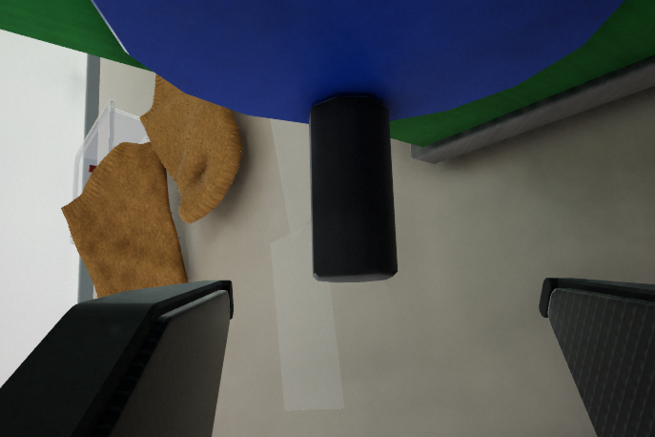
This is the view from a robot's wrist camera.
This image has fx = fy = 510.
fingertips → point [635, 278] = 81 millimetres.
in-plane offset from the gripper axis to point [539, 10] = Right: 23 millimetres; up: 38 millimetres.
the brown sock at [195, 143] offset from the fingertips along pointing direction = 236 millimetres.
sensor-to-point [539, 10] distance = 76 millimetres.
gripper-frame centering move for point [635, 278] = Right: 66 millimetres; down: 19 millimetres.
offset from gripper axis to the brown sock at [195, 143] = Left: 80 millimetres; down: 28 millimetres.
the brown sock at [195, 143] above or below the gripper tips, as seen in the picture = Above.
